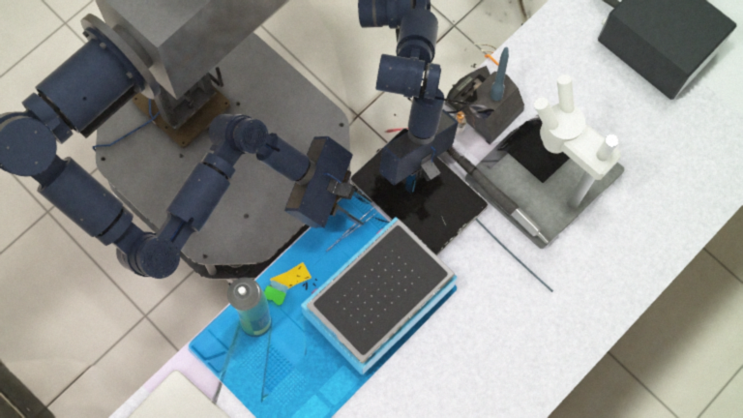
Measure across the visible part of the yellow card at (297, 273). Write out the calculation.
Real size ≈ 6.1 cm
Edges: (280, 283), (307, 269)
Size in pixels = sqrt((307 - 280)^2 + (283 - 269)^2) = 30 px
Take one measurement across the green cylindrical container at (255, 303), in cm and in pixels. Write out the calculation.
Real size ≈ 5.9 cm
Edges: (238, 312), (266, 299)
Size in pixels = sqrt((266 - 238)^2 + (312 - 299)^2) = 31 px
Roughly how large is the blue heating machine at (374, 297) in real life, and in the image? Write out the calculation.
Real size ≈ 25.9 cm
Edges: (329, 341), (427, 246)
Size in pixels = sqrt((427 - 329)^2 + (341 - 246)^2) = 136 px
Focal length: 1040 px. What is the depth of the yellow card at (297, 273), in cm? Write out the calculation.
Depth = focal length * real size / size in pixels = 1040 * 6.1 / 30 = 211.5 cm
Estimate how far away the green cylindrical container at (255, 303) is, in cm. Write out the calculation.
Depth = focal length * real size / size in pixels = 1040 * 5.9 / 31 = 197.9 cm
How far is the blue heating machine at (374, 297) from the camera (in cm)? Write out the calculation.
Depth = focal length * real size / size in pixels = 1040 * 25.9 / 136 = 198.1 cm
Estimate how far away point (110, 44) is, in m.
1.702
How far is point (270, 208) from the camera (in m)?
2.559
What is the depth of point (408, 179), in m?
2.082
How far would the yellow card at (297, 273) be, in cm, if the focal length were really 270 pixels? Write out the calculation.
Depth = focal length * real size / size in pixels = 270 * 6.1 / 30 = 54.9 cm
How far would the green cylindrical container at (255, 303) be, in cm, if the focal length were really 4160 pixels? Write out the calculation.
Depth = focal length * real size / size in pixels = 4160 * 5.9 / 31 = 791.7 cm
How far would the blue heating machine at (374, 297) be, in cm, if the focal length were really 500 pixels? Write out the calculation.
Depth = focal length * real size / size in pixels = 500 * 25.9 / 136 = 95.2 cm
